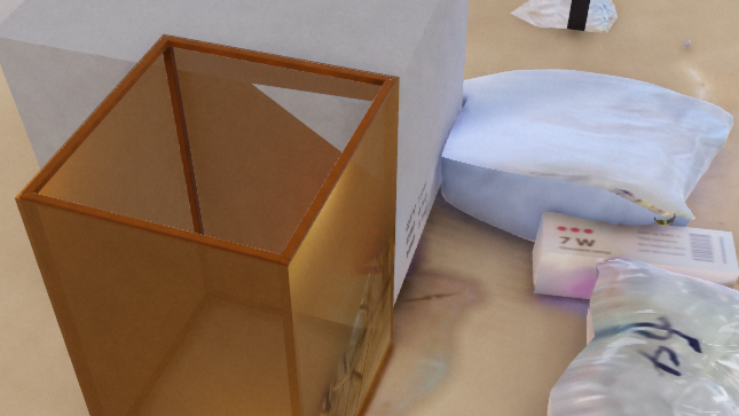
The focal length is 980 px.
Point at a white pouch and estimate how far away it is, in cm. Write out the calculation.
Position in the image: (578, 149)
Edge pixels: (447, 140), (701, 176)
Apparent size = √((701 - 447)² + (176 - 140)²) = 257 px
Physical size ≈ 17.3 cm
Depth = focal length × physical size / apparent size = 980 × 17.3 / 257 = 66.0 cm
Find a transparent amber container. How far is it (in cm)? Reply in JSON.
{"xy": [174, 321], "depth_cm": 46.3}
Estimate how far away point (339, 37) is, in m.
0.556
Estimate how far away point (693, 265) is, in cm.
61.5
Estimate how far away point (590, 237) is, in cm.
63.6
